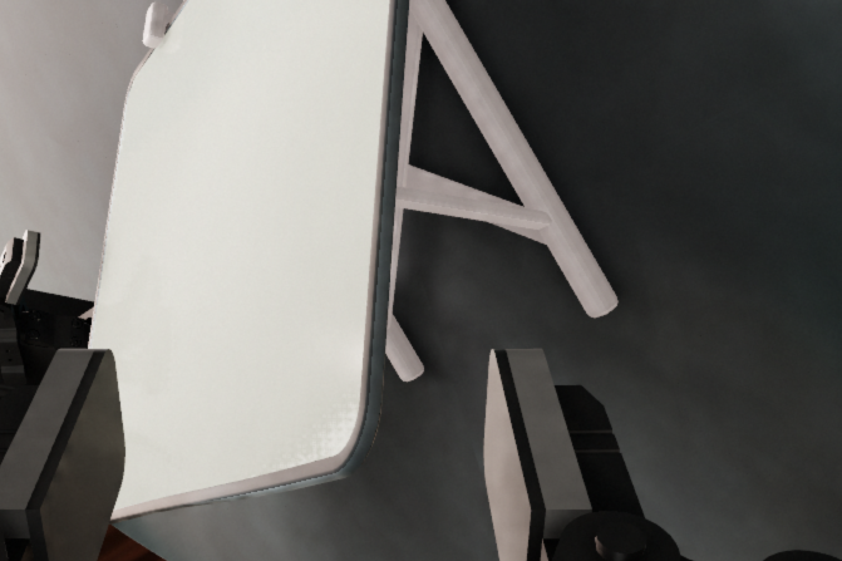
### Would moving the gripper 20 inches in its pointing direction leave it still before the white folding stand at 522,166?
No.

### Could you work out how far sideways the hand must move to line up with the white folding stand?
Right by 2.6 inches.

### sideways move needed to align with the spot at 412,207?
Right by 1.0 inches.

### What is the forward (approach-axis) distance from the jaw tips to the spot at 178,424?
Approximately 7.0 inches.

### The spot at 372,63 closer than 3 inches to the fingertips?
No.

### how far left-right is the spot at 178,424 relative to the hand
Left by 2.1 inches.

### what's the forward distance to the spot at 412,207 from the fingertips along the approach axis
Approximately 8.8 inches.

